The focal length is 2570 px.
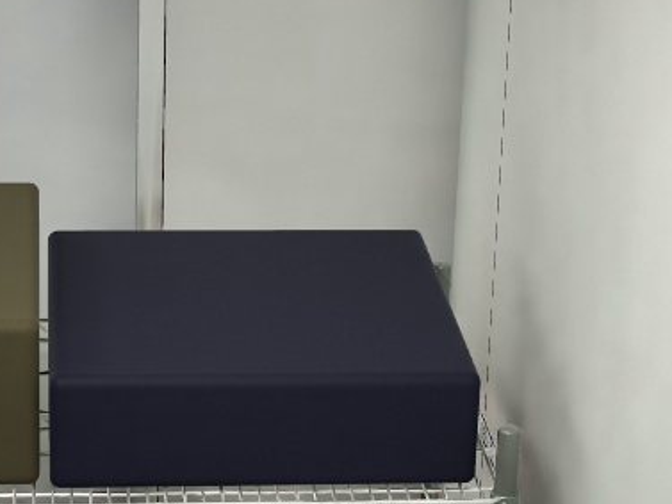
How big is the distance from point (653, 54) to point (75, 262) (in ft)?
2.905

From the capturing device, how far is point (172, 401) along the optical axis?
271.2 cm

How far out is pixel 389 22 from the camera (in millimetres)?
3691

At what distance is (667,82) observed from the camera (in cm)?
233.3

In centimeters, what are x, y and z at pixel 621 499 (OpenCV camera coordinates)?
(28.0, 24.4, 253.1)

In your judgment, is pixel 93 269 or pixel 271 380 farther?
pixel 93 269

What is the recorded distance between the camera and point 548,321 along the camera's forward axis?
9.747ft

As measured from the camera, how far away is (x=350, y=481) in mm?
2768

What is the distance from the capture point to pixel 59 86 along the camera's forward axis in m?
3.710

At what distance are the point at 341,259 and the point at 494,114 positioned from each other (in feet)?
1.468

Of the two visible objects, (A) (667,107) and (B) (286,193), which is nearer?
(A) (667,107)

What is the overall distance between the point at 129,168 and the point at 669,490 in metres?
1.603

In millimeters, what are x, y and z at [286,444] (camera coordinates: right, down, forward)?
(-53, 205, 2743)

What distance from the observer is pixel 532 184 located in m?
3.095

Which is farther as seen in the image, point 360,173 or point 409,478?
point 360,173

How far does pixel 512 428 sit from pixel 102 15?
47.02 inches

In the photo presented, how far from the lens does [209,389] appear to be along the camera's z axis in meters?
2.711
